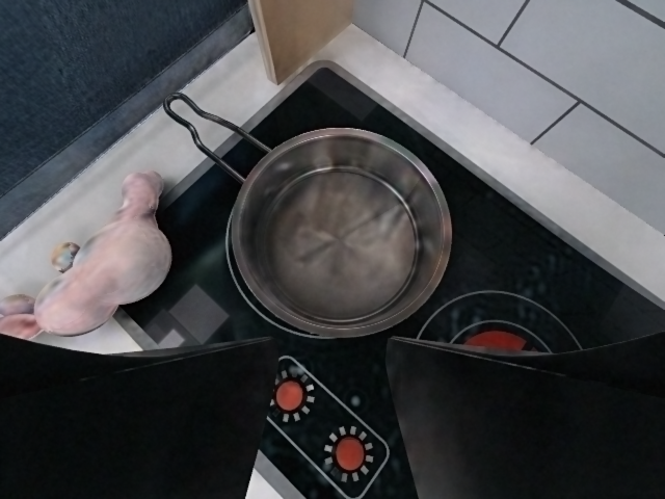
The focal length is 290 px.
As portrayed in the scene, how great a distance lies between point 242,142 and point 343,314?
0.375 ft

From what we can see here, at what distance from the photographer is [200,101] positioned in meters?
0.18

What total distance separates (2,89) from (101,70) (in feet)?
0.24

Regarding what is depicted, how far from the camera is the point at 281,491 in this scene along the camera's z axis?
127mm

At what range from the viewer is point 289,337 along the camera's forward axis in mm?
144

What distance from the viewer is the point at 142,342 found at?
0.464ft

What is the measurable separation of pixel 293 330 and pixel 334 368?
27 millimetres

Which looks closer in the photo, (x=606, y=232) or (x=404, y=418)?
(x=404, y=418)

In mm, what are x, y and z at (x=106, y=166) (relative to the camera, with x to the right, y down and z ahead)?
(-132, -48, 169)

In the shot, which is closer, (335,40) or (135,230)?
(135,230)

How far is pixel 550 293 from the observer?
0.15 metres

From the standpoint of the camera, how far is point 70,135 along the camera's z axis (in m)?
0.28

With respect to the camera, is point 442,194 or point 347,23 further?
point 347,23

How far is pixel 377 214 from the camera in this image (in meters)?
0.16

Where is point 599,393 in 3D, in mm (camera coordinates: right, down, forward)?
(21, 11, 23)

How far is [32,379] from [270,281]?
0.420 feet

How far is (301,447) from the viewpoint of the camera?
132 mm
